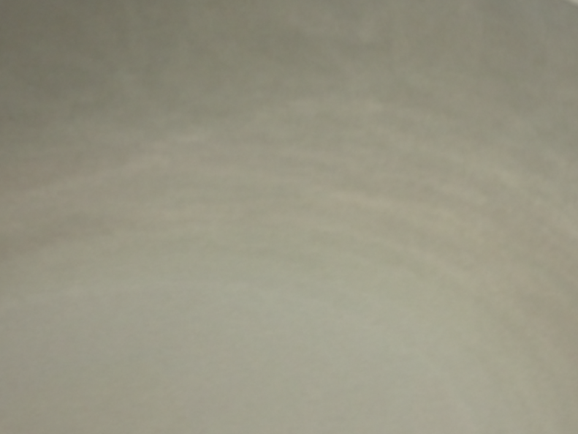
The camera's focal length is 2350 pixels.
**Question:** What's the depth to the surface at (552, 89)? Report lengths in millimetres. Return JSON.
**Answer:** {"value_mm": 364}

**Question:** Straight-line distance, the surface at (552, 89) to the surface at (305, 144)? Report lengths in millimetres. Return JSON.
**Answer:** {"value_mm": 50}

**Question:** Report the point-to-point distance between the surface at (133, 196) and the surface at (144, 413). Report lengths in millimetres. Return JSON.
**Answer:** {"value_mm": 58}

